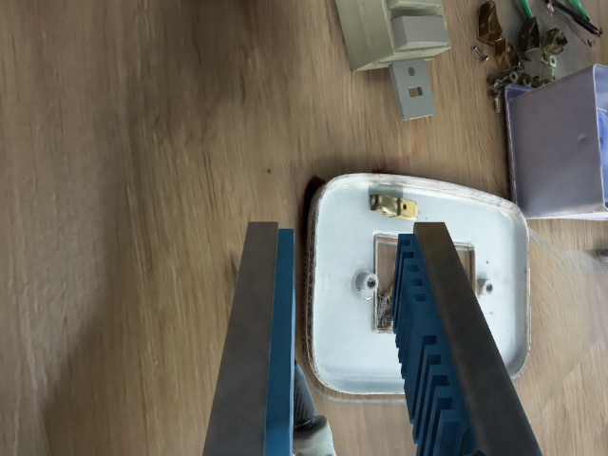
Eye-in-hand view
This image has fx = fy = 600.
From the fingertips, the distance to the brown metal terminal at pixel (495,31) comes to 23.2 cm.
The lateral offset of the brass terminal block from the gripper fingertips is 3.0 cm right.
Right now, the point at (559,126) is 20.1 cm from the gripper tips.
The side-to-side move that centers the gripper on the grey switch rocker is 3.3 cm right.
To be level with the brass terminal block, the gripper must still advance 12.1 cm.
Along where the gripper points, the separation between its tips and the grey switch rocker is 13.4 cm.
